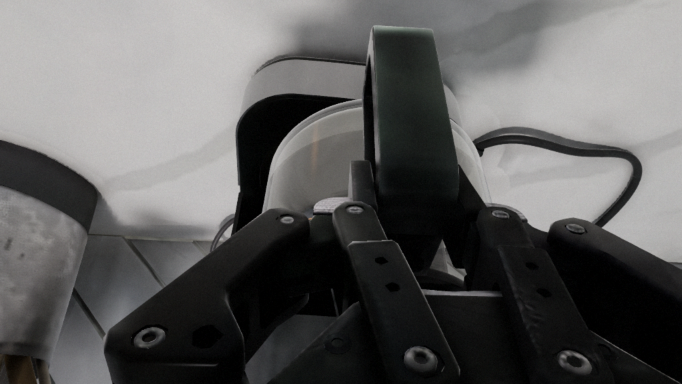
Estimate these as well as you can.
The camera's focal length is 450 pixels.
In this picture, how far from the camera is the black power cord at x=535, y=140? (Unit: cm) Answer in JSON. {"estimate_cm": 30.8}
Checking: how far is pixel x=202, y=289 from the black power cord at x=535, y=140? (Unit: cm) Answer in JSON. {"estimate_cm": 27.5}
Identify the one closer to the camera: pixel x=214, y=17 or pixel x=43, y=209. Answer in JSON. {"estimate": "pixel x=214, y=17"}
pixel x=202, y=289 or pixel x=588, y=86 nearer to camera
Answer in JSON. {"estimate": "pixel x=202, y=289"}
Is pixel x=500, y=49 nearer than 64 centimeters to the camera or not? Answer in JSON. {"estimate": true}
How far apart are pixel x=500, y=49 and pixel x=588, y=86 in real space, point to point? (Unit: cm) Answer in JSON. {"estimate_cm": 7.0}
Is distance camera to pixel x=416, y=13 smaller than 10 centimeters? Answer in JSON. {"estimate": false}
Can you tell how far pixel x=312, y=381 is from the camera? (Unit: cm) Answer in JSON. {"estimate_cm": 7.5}
